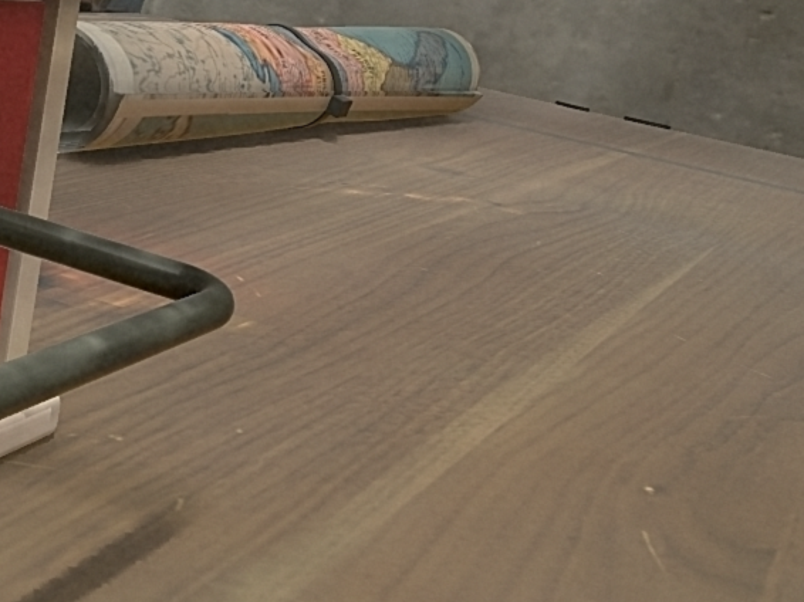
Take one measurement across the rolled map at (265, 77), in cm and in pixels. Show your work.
True span ≈ 5.8 cm
Edges: (260, 25), (271, 130)
Apparent span = √((271 - 260)² + (130 - 25)²) = 106 px
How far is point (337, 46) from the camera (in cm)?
88.7
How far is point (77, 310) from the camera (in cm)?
43.9
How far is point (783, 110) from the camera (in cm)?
122.5
